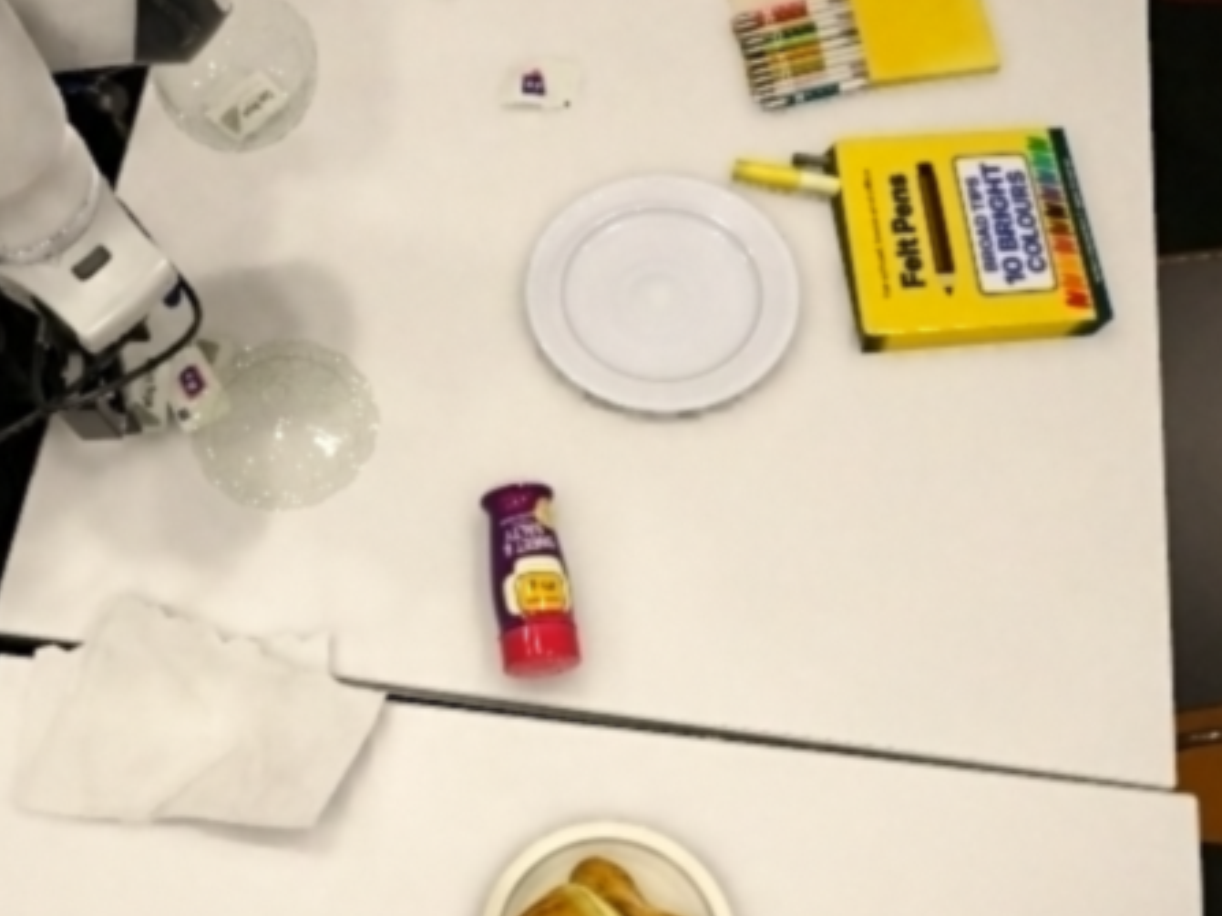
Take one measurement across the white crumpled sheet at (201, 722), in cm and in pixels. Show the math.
Physical size ≈ 11.5 cm
Opposite edges: (185, 817), (216, 634)
Size in the image = √((216 − 185)² + (817 − 634)²) = 186 px
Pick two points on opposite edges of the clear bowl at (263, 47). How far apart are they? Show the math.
Physical size ≈ 12.4 cm
Opposite edges: (184, 131), (306, 21)
Size in the image = √((306 − 184)² + (131 − 21)²) = 164 px
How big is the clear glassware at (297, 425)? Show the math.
Physical size ≈ 12.6 cm
Opposite edges: (192, 425), (377, 425)
Size in the image = 377 − 192 = 185 px
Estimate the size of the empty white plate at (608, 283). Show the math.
Physical size ≈ 18.9 cm
Opposite edges: (525, 293), (800, 293)
Size in the image = 800 − 525 = 275 px
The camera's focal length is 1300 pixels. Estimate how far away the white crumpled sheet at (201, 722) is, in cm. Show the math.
Distance = focal length × physical size / size in the image = 1300 × 11.5 / 186 = 80.4 cm
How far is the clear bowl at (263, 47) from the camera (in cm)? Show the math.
Distance = focal length × physical size / size in the image = 1300 × 12.4 / 164 = 98.3 cm
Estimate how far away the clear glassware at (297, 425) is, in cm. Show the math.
Distance = focal length × physical size / size in the image = 1300 × 12.6 / 185 = 88.5 cm
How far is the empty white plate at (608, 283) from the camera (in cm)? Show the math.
Distance = focal length × physical size / size in the image = 1300 × 18.9 / 275 = 89.3 cm
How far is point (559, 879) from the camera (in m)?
0.775
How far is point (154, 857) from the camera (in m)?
0.797
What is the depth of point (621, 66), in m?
0.988
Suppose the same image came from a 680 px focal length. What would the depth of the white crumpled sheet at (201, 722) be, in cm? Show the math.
Distance = focal length × physical size / size in the image = 680 × 11.5 / 186 = 42.0 cm
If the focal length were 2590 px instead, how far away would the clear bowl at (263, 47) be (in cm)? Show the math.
Distance = focal length × physical size / size in the image = 2590 × 12.4 / 164 = 195.8 cm
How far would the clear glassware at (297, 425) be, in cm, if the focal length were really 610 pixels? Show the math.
Distance = focal length × physical size / size in the image = 610 × 12.6 / 185 = 41.5 cm
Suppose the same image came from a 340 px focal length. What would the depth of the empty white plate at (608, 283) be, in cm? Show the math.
Distance = focal length × physical size / size in the image = 340 × 18.9 / 275 = 23.4 cm
